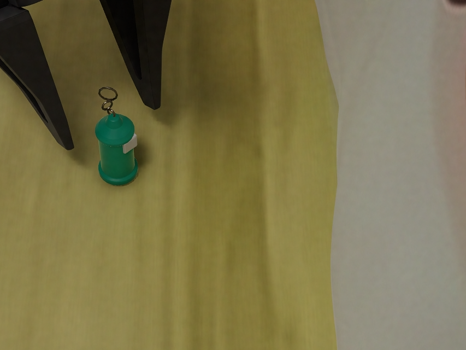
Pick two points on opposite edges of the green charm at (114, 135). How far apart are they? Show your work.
Actual size: about 1.7 cm
Edges: (96, 137), (135, 134)
Size in the image = sqrt((135 - 96)^2 + (137 - 134)^2) = 39 px
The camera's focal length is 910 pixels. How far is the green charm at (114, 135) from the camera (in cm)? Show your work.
Distance from the camera = focal length * actual size / size in the image = 910 * 1.7 / 39 = 39.7 cm
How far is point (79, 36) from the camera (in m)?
0.492
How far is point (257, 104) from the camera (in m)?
0.464
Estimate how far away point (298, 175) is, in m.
0.437
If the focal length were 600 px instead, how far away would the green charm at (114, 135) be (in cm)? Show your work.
Distance from the camera = focal length * actual size / size in the image = 600 * 1.7 / 39 = 26.2 cm
